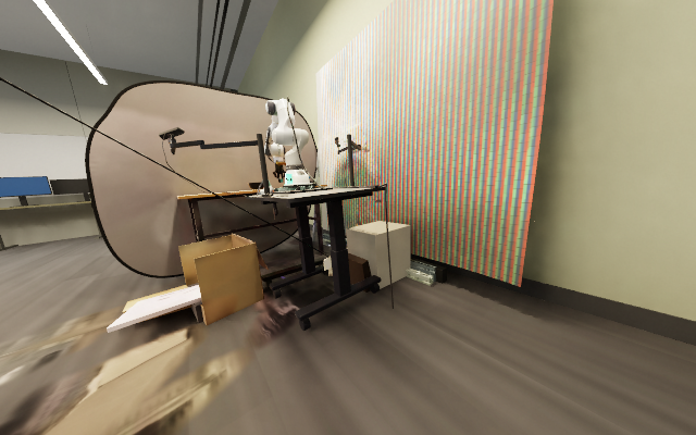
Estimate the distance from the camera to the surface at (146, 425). 71 cm
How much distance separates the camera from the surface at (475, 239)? 124 cm
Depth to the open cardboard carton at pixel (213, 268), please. 122 cm
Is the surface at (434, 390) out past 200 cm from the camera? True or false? false
